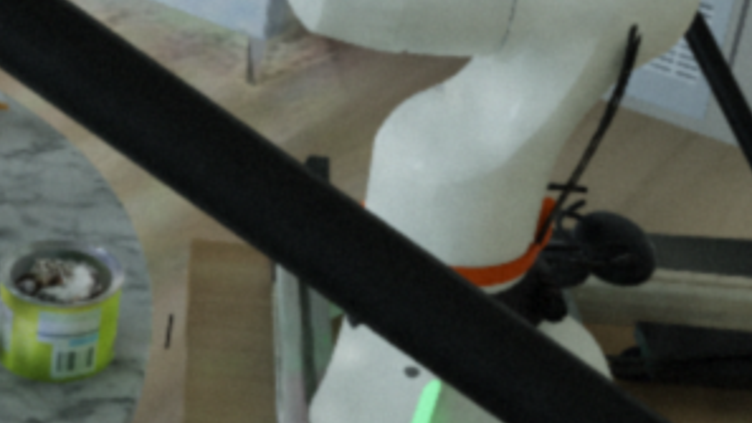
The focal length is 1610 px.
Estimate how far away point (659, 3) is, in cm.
93.7
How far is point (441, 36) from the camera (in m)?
0.926
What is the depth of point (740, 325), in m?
1.342
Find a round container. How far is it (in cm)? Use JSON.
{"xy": [34, 330], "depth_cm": 107.9}
